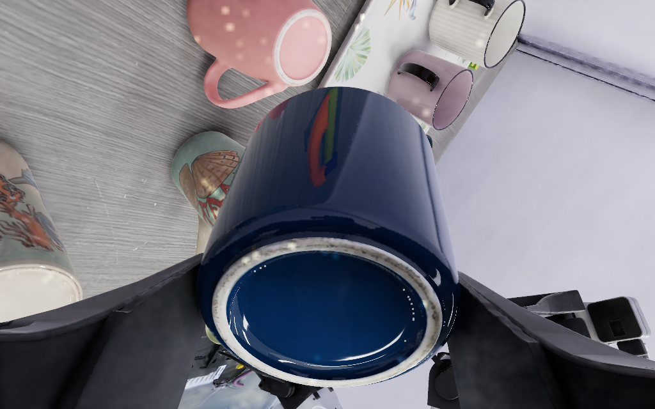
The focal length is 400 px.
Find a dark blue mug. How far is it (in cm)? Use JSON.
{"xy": [311, 266], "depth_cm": 11.4}
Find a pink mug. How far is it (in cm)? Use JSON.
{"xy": [287, 45], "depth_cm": 29.5}
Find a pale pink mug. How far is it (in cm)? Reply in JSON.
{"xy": [439, 86], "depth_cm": 51.9}
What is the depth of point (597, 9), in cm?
65.7
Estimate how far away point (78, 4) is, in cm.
27.8
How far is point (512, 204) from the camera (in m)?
0.84
